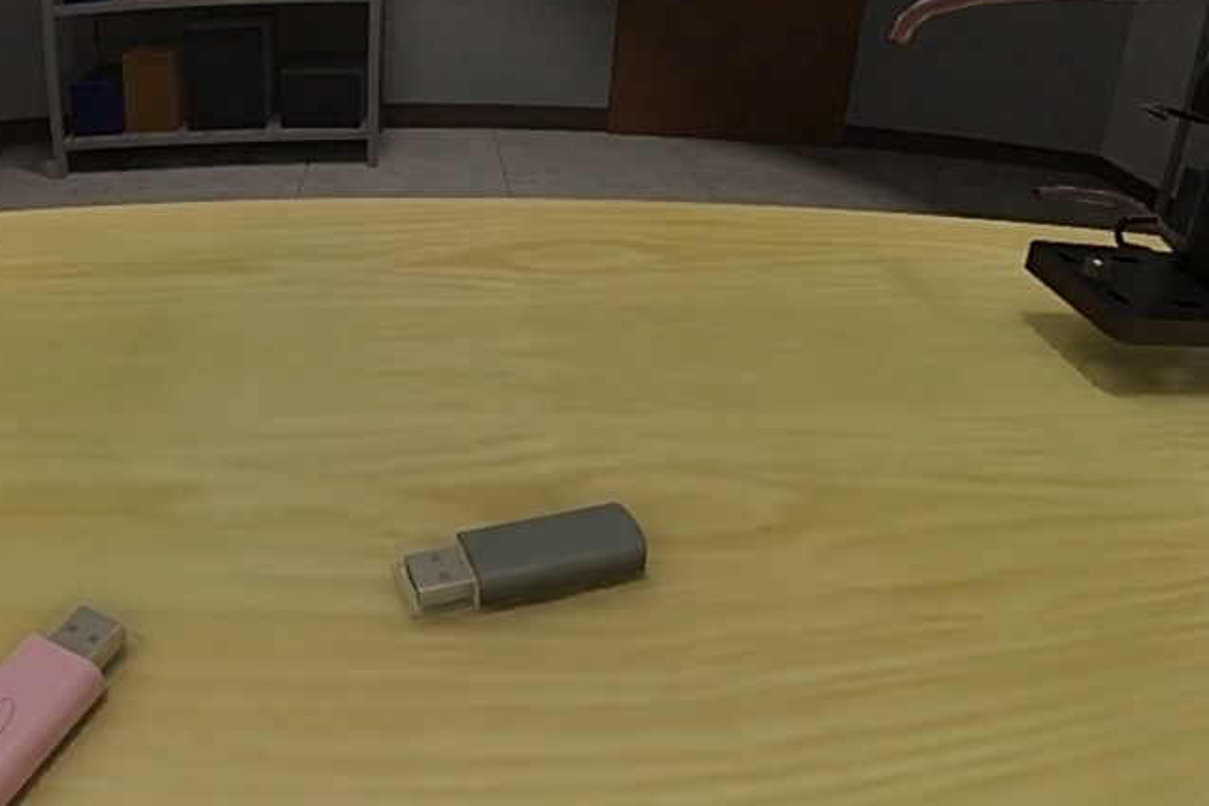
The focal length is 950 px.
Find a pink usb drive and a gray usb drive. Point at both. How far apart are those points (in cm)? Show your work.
Pink usb drive: pixel (6, 727), depth ~ 13.6 cm
Gray usb drive: pixel (513, 565), depth ~ 19.4 cm
Difference across the image ~ 9.0 cm
Depth difference = 19.4 - 13.6 = 5.8 cm
Straight-line distance = sqrt(difference across the image**2 + depth difference**2) = sqrt(9.0**2 + 5.8**2) = 10.7 cm
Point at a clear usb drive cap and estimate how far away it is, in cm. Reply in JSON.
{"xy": [99, 642], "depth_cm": 15.8}
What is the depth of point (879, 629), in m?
0.20
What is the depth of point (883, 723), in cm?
17.6
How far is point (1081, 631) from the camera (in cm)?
20.3
